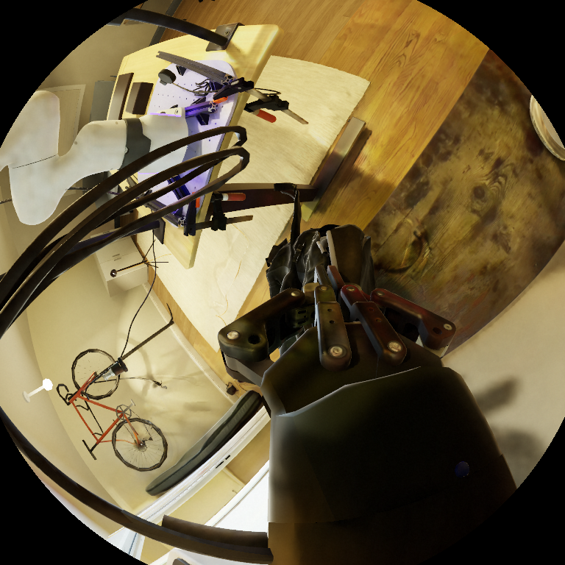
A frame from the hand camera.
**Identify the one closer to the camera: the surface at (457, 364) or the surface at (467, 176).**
surface at (467, 176)

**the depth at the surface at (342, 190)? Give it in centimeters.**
112.0

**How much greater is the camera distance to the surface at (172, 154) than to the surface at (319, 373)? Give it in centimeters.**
29.2

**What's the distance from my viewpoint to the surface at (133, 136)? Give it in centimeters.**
27.3

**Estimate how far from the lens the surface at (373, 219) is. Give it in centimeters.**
40.2

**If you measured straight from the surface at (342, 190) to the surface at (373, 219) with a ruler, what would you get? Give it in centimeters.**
83.4

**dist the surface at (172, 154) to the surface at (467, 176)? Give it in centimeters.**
59.5

